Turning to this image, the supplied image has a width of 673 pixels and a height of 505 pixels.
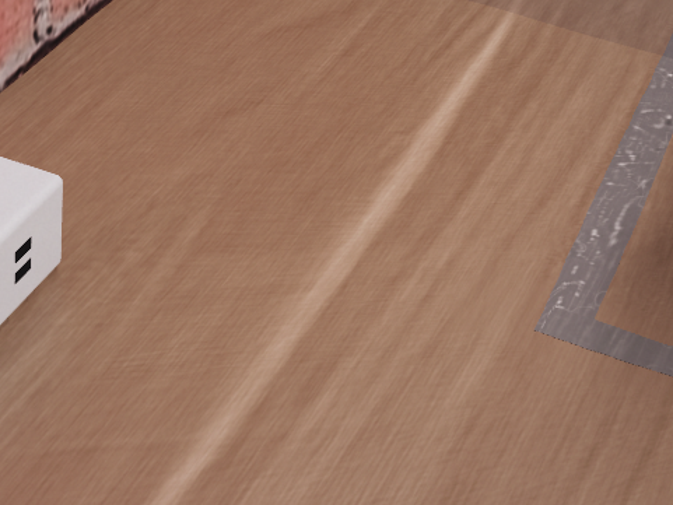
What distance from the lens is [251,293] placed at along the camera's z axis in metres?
0.743

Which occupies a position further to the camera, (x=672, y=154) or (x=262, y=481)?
(x=672, y=154)

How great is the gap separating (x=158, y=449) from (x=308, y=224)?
0.163 metres

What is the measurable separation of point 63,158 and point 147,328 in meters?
0.126

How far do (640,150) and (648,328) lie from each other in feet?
0.465

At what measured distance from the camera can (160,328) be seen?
2.353 feet

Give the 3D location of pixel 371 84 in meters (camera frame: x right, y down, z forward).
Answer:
(0.017, -0.082, 0.893)

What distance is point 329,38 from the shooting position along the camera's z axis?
0.927 metres

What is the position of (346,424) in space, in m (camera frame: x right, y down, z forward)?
(0.004, 0.065, 0.682)

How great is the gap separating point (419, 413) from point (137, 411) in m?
0.107

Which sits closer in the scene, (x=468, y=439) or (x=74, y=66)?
(x=468, y=439)

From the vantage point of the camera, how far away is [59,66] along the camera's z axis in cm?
87.4

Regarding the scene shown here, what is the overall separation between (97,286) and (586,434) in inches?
8.08

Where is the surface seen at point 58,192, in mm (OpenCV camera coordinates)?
(-110, -24, 715)

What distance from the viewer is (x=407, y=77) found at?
0.902 m

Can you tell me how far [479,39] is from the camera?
943 millimetres

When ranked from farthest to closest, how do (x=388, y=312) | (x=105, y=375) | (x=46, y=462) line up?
(x=388, y=312)
(x=105, y=375)
(x=46, y=462)

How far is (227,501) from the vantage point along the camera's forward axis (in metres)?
0.641

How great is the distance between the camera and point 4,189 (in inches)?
27.70

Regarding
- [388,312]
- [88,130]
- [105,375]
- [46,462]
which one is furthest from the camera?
[88,130]

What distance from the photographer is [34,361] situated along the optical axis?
0.692 m

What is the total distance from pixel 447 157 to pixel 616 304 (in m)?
0.124

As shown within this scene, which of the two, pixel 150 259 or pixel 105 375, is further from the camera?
pixel 150 259
